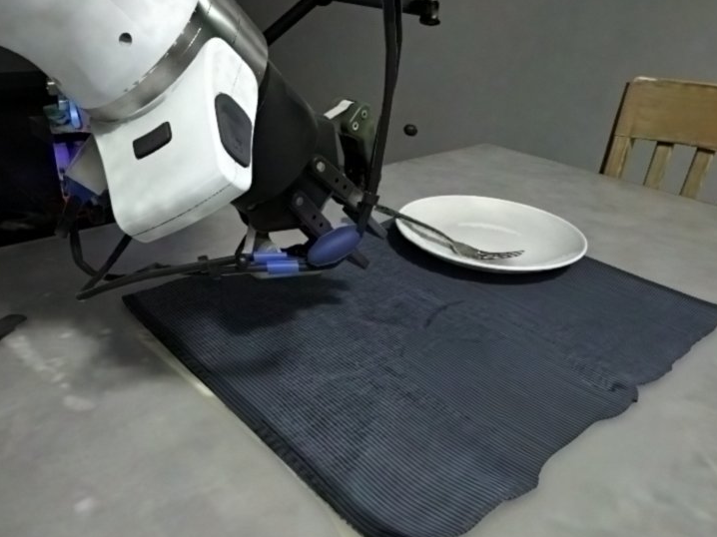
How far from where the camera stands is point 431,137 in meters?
2.186

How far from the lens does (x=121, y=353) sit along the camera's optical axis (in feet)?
1.320

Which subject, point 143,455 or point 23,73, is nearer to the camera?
point 143,455

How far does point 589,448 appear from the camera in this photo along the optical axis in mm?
348

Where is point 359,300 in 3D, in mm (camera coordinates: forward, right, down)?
(490, 1, 29)

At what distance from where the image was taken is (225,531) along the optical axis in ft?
0.905

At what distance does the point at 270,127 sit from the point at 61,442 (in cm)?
21.8

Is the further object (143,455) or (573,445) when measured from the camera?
(573,445)

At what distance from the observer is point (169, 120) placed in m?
0.243

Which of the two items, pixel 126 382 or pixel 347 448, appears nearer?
pixel 347 448

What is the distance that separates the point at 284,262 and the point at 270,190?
5.9 cm

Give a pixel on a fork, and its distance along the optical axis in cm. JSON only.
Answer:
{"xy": [467, 251], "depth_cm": 57.1}

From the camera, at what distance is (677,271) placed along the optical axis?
1.953 ft

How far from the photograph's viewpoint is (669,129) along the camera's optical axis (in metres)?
0.935

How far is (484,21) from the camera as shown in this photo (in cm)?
190.7

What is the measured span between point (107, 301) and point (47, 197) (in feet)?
1.061

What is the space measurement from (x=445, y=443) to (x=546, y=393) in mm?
95

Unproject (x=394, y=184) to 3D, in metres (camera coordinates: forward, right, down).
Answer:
(0.802, 0.051, -0.118)
